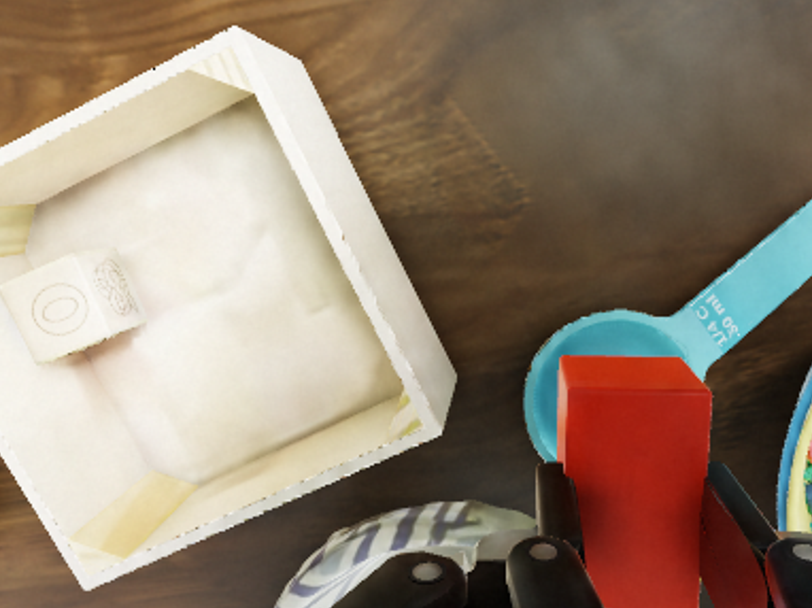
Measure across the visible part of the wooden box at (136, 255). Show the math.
True size ≈ 13.1 cm
Edges: (63, 115), (269, 509)
Size in the image = sqrt((269 - 63)^2 + (509 - 115)^2) = 445 px
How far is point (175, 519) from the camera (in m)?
0.257
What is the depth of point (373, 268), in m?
0.231
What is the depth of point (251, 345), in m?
0.281
